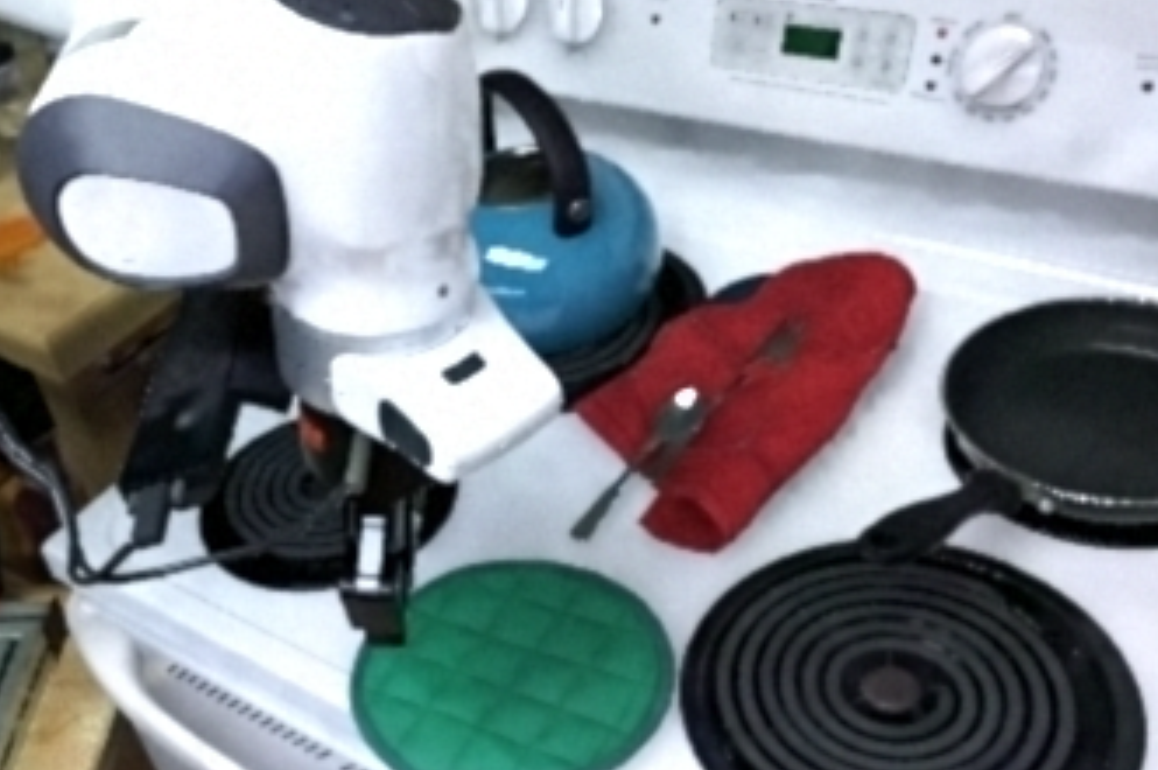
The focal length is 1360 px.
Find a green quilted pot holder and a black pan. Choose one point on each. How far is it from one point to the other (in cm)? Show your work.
Green quilted pot holder: at (572, 691), depth ≈ 80.8 cm
Black pan: at (1149, 428), depth ≈ 87.5 cm
Offset in the image plane ≈ 41.0 cm
Depth offset = 87.5 − 80.8 = 6.7 cm
Total distance = √(offset in the image plane² + depth offset²) = √(41.0² + 6.7²) = 41.5 cm
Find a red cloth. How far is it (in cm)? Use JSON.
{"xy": [722, 505], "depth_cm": 88.3}
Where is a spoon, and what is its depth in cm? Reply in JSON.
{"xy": [585, 526], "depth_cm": 91.4}
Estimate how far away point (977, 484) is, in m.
0.799
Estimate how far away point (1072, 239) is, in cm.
99.7
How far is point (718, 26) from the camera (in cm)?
103.2
